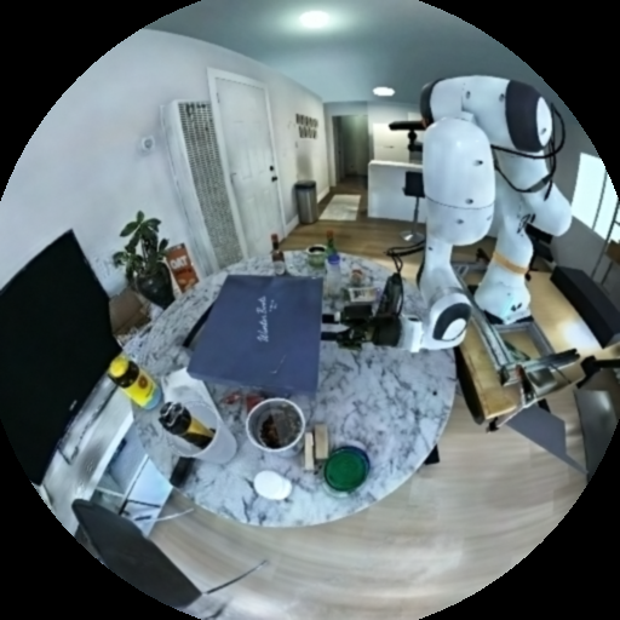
Q: From the camera's point of view, which is nearer: the potted plant near (160, 290) or the black rounded block near (185, 466)?
A: The black rounded block.
Q: Compare the depth of the spot at pixel (332, 407) and the spot at pixel (96, 313); which is closer to the camera?
A: I'd say the spot at pixel (332, 407).
Q: What's the range from the camera to the spot at pixel (98, 408)? Roughly is fine.
A: It's roughly 58 centimetres from the lens.
Q: Distance of the spot at pixel (332, 555) from camera < 29 centimetres?
A: no
Q: If you measured from the camera, how much farther would the spot at pixel (224, 257) be than the spot at pixel (510, 227)? Roughly is fine.
A: Approximately 130 centimetres.
Q: Is the spot at pixel (348, 368) more distant from the camera than 40 centimetres?
A: yes
Q: Please compute the straight-line distance between the potted plant near (160, 290) and the black rounded block near (185, 466). Roughly is fine.
A: Roughly 78 centimetres in a straight line.
